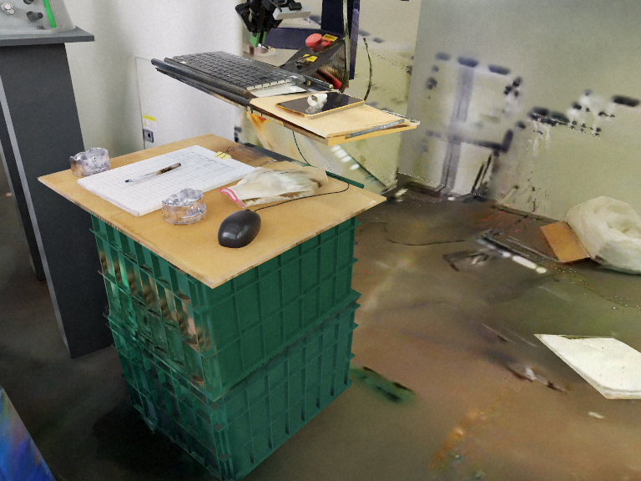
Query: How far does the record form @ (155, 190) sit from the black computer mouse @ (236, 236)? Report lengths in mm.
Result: 270 millimetres
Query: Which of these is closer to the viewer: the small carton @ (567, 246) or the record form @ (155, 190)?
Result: The record form
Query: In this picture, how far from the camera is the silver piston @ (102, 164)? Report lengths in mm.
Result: 1130 millimetres
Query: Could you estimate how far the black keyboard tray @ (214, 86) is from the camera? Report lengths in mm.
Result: 1011 millimetres
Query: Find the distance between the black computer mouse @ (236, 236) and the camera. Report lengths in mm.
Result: 871 millimetres
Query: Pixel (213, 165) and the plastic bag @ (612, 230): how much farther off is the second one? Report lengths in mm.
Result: 823 millimetres
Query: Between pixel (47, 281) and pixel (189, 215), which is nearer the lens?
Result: Pixel (189, 215)
